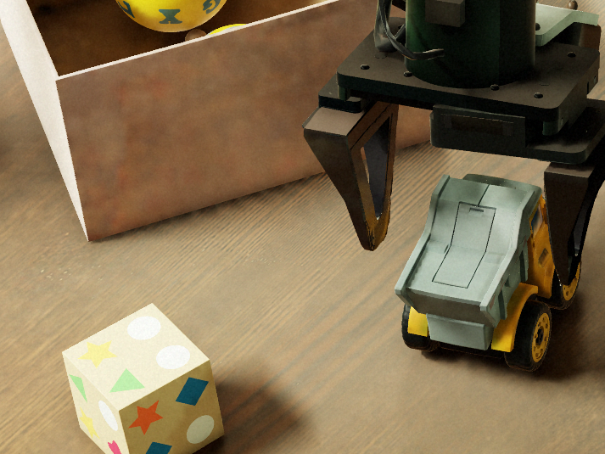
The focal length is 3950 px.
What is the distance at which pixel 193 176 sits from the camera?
190.3 cm

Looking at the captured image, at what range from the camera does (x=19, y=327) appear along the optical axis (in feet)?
6.145

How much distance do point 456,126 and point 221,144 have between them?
0.676 feet

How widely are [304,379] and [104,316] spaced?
110 millimetres

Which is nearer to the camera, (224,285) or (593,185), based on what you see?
(593,185)

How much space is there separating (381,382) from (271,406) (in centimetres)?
5.2

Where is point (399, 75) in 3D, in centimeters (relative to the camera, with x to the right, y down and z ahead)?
(4.2, -6.6, 173.0)

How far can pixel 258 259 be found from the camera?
6.192 feet

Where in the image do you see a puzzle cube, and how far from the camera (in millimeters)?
(119, 367), 1772 millimeters

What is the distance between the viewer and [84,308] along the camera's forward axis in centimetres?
187.7

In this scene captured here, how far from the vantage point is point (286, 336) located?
6.056 ft

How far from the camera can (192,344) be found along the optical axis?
1.778 metres

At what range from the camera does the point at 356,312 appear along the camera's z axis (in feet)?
6.076

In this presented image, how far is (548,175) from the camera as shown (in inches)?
67.31

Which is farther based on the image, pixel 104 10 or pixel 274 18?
pixel 104 10

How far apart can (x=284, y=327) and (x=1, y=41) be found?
0.275 meters

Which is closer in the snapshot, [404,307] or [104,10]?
[404,307]

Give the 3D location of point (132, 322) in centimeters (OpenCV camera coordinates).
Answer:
(-7.7, 4.3, 179.3)
